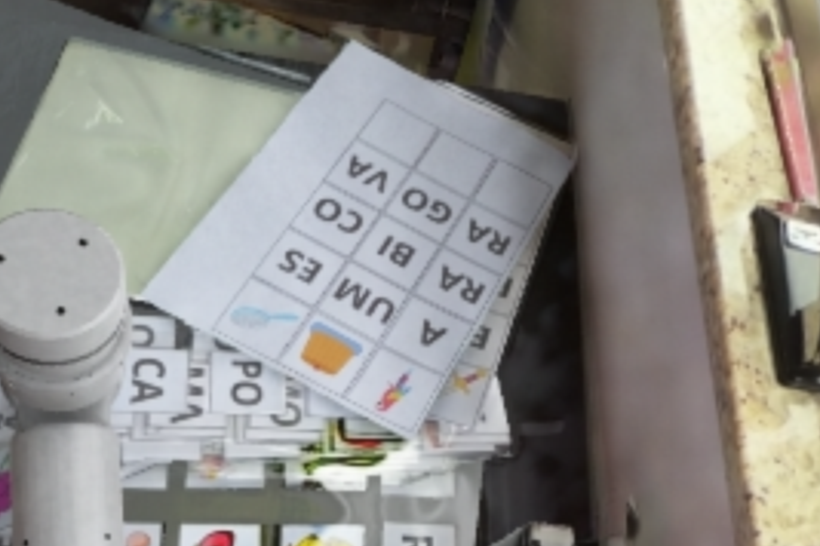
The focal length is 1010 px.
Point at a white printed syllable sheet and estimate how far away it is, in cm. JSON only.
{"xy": [410, 240], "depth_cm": 75.1}
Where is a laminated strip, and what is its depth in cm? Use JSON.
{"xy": [370, 526], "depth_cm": 65.2}
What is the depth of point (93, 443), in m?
0.525
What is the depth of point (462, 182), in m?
0.788
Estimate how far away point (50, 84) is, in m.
0.752
